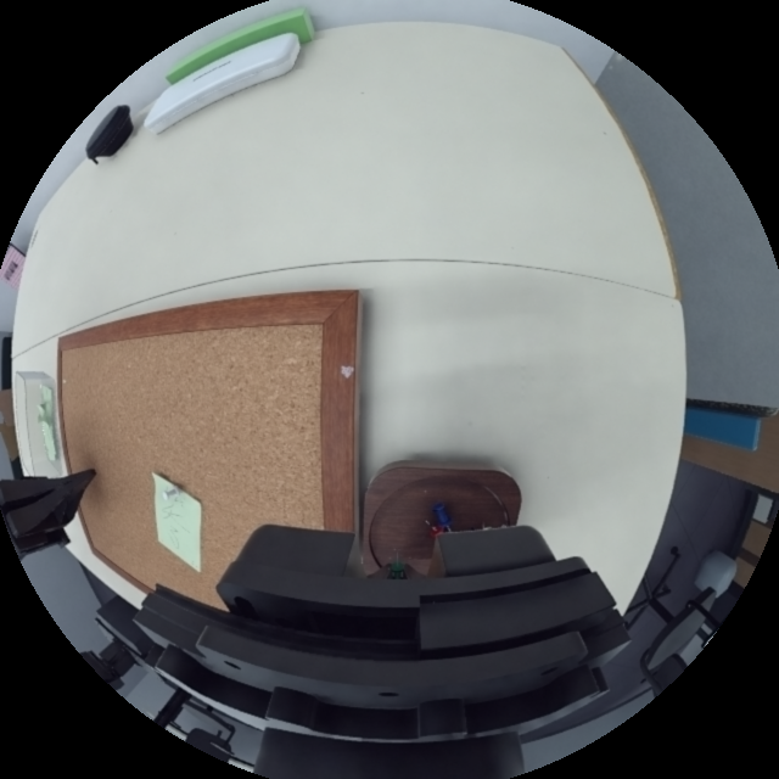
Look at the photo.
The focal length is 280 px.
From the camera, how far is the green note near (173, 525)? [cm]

It's roughly 15.8 centimeters from the lens.

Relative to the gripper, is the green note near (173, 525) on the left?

Yes.

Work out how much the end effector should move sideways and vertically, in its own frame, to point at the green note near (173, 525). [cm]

Move 17.6 centimeters left and 1.4 centimeters down.

